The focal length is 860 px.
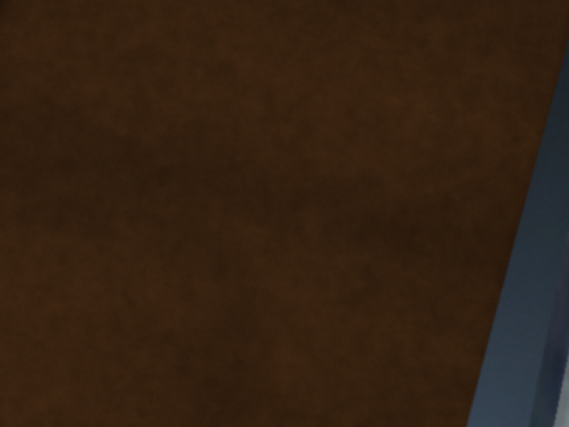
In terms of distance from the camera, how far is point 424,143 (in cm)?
14.6

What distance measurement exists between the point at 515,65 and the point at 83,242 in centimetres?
7.9

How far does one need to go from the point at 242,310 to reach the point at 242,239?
12mm

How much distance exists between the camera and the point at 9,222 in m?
0.146

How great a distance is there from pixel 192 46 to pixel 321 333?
5.3 centimetres

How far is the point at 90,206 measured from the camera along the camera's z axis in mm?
146

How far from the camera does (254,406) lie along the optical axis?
145 mm

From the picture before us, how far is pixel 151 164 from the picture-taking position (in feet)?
0.481

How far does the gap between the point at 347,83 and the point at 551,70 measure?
0.112ft

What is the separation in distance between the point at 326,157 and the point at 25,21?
0.186ft

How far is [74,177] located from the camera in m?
0.146

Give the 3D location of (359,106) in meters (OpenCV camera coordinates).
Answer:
(0.013, -0.018, 0.146)

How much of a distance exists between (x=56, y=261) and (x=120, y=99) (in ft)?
0.097

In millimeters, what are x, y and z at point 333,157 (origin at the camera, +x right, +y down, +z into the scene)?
(8, -9, 146)

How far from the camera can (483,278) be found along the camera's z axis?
0.145m

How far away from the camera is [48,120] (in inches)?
5.77

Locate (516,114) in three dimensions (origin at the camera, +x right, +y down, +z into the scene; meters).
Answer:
(0.039, -0.017, 0.146)

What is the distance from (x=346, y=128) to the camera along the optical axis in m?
0.146
